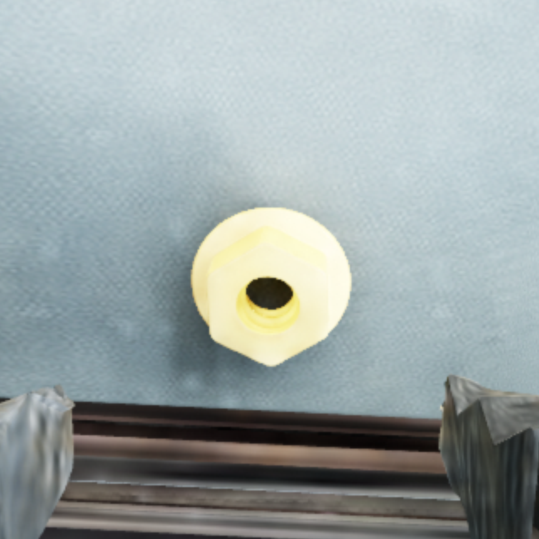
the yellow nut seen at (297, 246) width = 3 centimeters
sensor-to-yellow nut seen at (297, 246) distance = 12 centimeters
